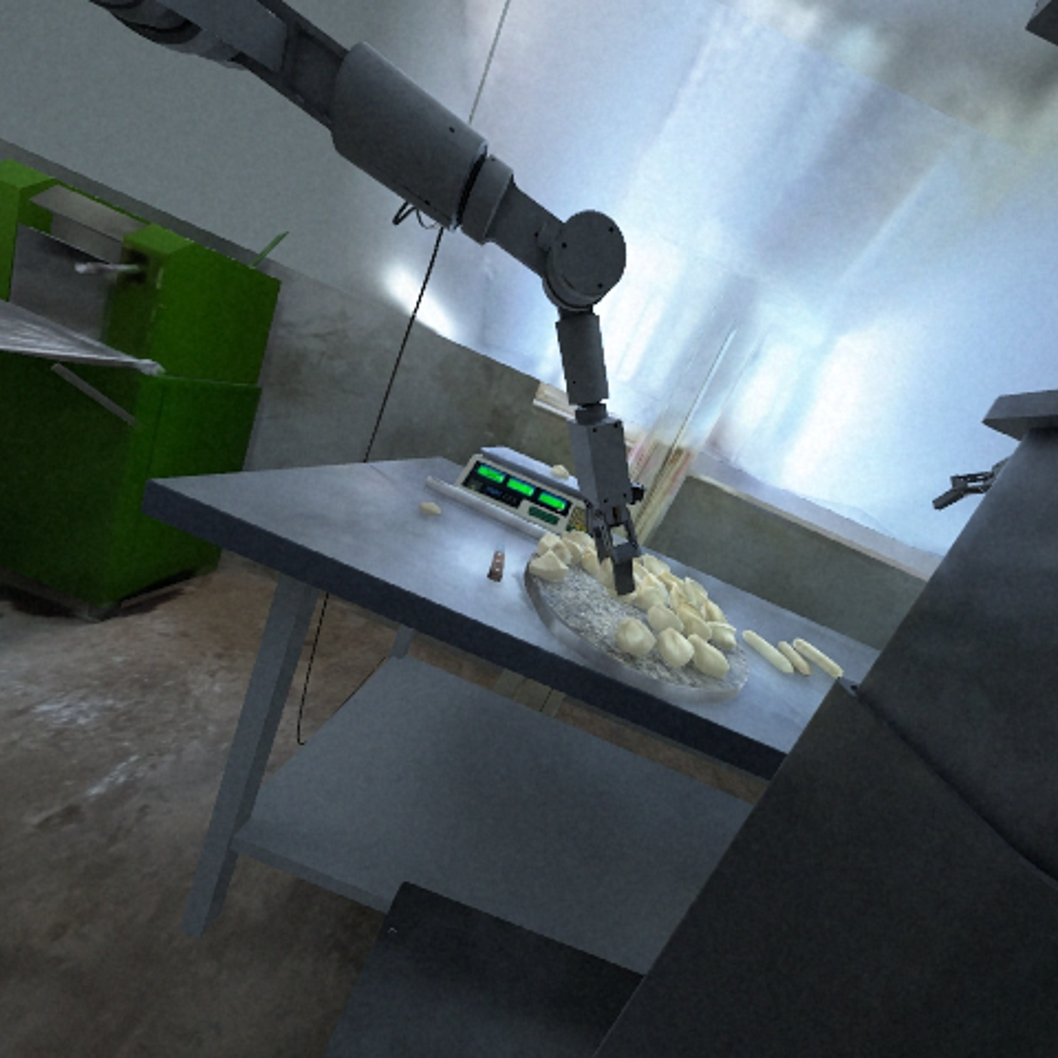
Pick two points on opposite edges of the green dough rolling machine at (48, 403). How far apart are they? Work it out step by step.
Actual size ≈ 107.1 cm
Edges: (8, 568), (100, 198)
Size in pixels = √((100 - 8)² + (568 - 198)²) = 381 px
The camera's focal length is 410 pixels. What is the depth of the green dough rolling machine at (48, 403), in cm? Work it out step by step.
Depth = focal length · actual size / size in pixels = 410 · 107.1 / 381 = 115.3 cm
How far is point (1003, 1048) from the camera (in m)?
0.16
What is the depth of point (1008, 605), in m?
0.20
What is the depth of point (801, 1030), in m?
0.20
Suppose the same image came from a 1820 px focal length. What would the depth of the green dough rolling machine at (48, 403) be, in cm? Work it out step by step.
Depth = focal length · actual size / size in pixels = 1820 · 107.1 / 381 = 511.6 cm
